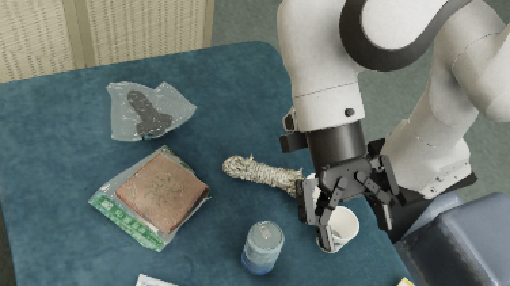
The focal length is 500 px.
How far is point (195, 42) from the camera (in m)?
1.896
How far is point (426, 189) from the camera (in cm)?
109.9
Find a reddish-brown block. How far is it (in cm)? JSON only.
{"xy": [170, 190], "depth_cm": 98.6}
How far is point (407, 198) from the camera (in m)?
1.080
